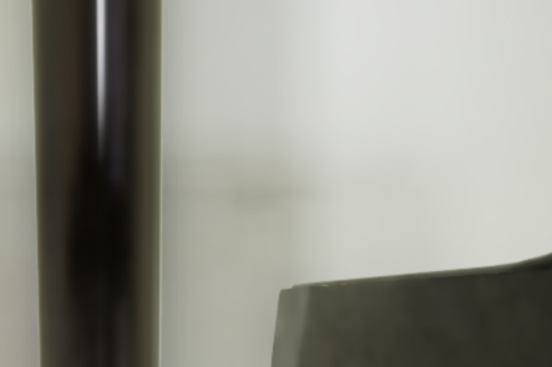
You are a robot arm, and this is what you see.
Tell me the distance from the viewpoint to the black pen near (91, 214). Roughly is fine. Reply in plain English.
The black pen near (91, 214) sits about 0.12 metres away.
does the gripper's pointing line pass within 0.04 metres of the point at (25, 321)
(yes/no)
Yes
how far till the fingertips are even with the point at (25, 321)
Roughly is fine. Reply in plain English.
Close to 0.02 metres.
